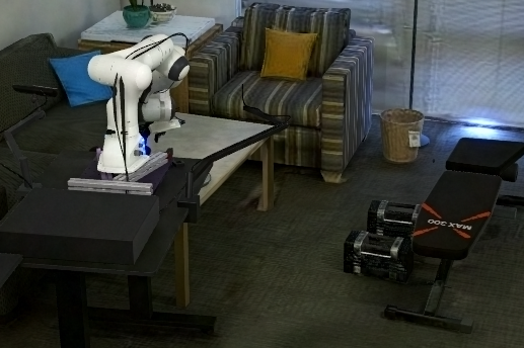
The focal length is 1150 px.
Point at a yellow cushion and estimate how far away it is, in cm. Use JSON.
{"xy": [284, 50], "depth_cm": 632.2}
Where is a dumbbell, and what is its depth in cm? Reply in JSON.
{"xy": [361, 257], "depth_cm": 524.6}
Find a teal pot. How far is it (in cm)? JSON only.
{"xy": [133, 19], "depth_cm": 627.6}
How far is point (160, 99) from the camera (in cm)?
480.6
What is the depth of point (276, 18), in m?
6.456
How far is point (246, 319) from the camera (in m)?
4.893
